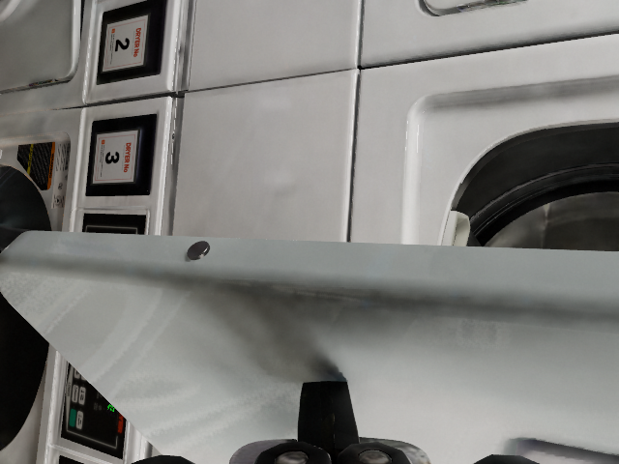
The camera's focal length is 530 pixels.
Depth-wise, the spot at (144, 3) or the spot at (241, 267): which comes first? Reply in plain English. -> I'd say the spot at (241, 267).
Depth-wise, the spot at (67, 13) or the spot at (25, 217): which comes first? Reply in plain English. -> I'd say the spot at (67, 13).
Depth-wise, the spot at (467, 418) or the spot at (7, 423): which comes first? Reply in plain English. -> I'd say the spot at (467, 418).
Camera distance of the spot at (288, 256) in meters? Reply in plain English. -> Around 0.113 metres.
